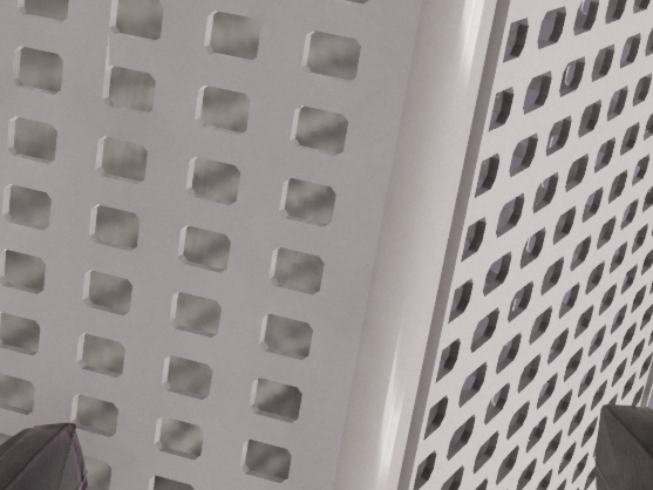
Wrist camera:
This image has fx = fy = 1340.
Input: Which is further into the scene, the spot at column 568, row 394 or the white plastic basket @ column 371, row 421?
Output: the spot at column 568, row 394
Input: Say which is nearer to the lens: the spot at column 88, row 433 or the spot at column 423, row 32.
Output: the spot at column 423, row 32
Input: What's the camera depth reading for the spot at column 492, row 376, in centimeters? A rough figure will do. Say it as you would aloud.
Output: twenty-four centimetres
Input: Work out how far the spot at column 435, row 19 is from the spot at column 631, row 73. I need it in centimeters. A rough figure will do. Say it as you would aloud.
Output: nine centimetres
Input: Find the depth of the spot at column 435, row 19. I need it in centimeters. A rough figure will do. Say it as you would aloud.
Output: eighteen centimetres
